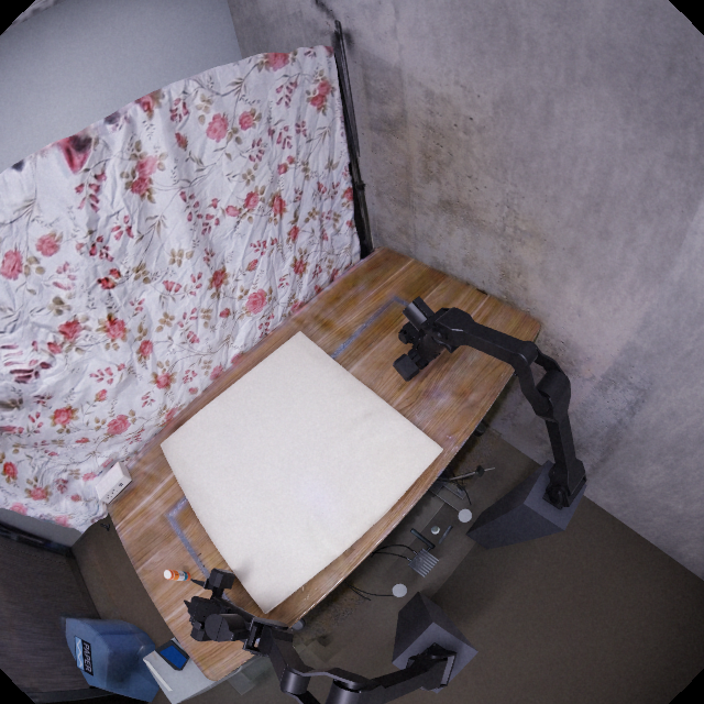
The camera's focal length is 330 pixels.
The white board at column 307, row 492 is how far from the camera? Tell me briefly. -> Approximately 77.0 centimetres.
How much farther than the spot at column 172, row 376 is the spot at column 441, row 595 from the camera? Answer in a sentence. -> I'd say 31.6 centimetres.
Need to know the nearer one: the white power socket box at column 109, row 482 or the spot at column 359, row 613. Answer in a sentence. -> The white power socket box at column 109, row 482 sits closer.
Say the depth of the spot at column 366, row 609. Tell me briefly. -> Depth: 120.2 centimetres.
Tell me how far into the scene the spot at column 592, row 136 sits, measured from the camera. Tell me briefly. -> 49.6 centimetres or so.
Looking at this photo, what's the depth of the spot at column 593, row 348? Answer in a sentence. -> It's about 86.9 centimetres away.
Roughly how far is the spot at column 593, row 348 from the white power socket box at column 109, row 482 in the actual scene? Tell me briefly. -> About 165.0 centimetres.
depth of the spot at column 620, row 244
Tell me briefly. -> Looks like 61.1 centimetres.
